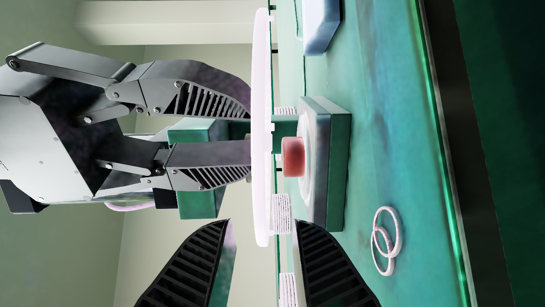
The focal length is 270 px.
From the viewpoint of this shot, is the angular box near (329, 7) under 10 cm away?
1. No 2. Yes
1
how far is the angular box near (329, 7) from the press machine near (321, 168) in real life
1. 3.0 cm 2. 5.2 cm 3. 15.3 cm 4. 8.9 cm
3
Of the pale pink ring near (389, 208) and the press machine near (321, 168), which one is farther from the camera?
1. the pale pink ring 2. the press machine
2
